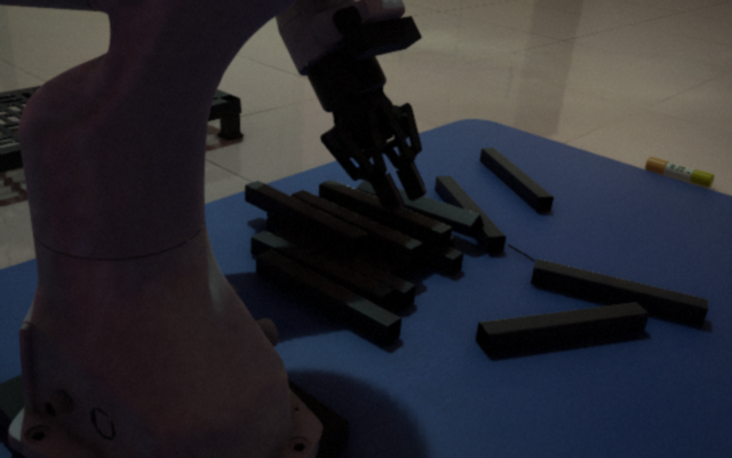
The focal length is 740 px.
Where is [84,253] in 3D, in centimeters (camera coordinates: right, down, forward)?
(-17.0, 1.5, 44.6)

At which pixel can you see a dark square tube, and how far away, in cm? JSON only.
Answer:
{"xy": [404, 298], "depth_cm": 72.2}

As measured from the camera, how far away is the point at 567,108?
1363mm

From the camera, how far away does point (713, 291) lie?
78.4 centimetres

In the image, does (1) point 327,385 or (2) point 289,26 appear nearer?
(1) point 327,385

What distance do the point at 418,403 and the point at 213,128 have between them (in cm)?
66.9

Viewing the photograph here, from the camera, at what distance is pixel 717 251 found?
0.870 m

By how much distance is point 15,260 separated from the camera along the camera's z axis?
0.743 metres

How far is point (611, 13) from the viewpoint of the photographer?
2.324 m

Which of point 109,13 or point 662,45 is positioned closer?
point 109,13

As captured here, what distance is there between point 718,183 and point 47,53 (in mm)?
1215

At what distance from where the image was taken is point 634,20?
2.246 m

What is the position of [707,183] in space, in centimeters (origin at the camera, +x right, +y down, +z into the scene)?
(48.5, -6.4, 104.7)

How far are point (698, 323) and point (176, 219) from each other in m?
0.521

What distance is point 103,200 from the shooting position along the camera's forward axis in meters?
0.430

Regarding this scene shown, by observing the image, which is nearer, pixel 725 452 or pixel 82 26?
pixel 725 452

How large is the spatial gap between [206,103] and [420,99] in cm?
93.2

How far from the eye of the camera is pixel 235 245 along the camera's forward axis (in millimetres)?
793
